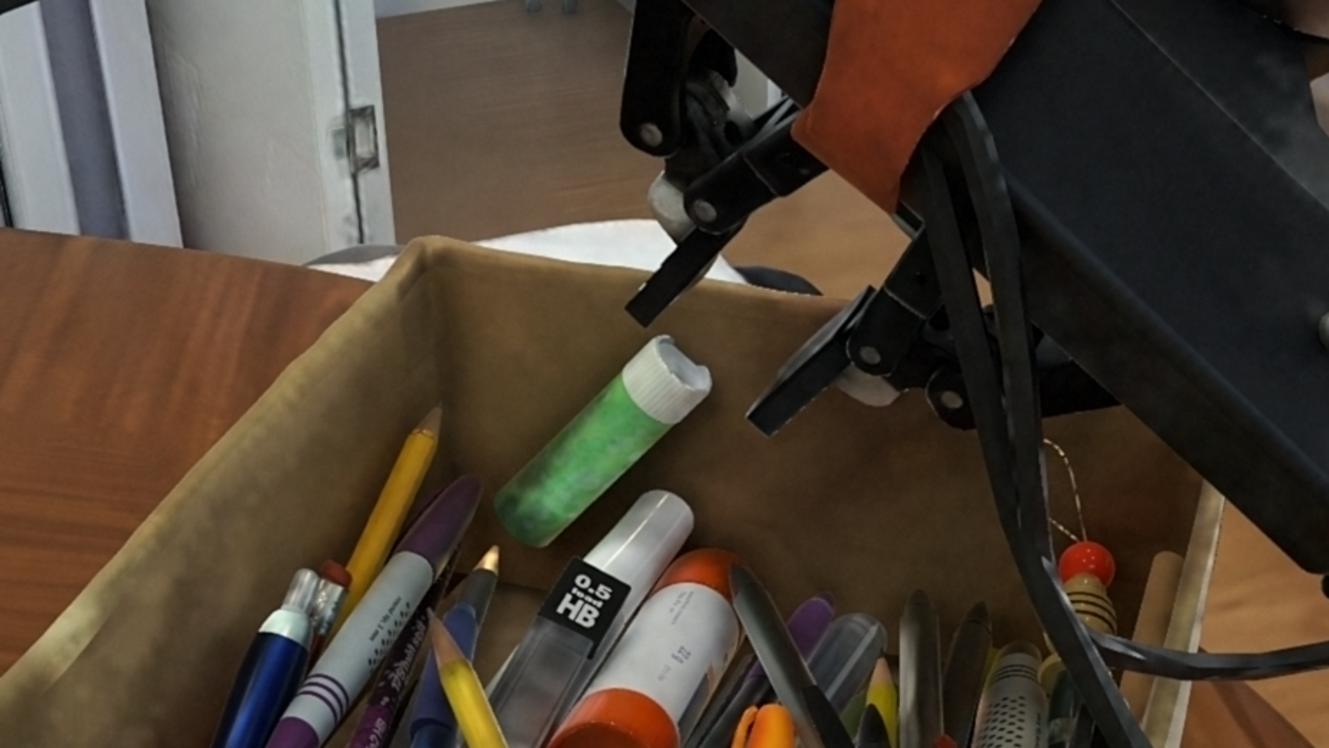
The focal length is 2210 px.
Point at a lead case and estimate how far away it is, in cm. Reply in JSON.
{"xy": [536, 684], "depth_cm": 47.1}
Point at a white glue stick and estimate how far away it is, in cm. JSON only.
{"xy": [692, 645], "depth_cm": 50.3}
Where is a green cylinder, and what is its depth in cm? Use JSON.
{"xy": [626, 409], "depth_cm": 52.8}
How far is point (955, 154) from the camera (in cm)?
29.3
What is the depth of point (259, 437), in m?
0.47
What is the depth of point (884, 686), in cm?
49.9
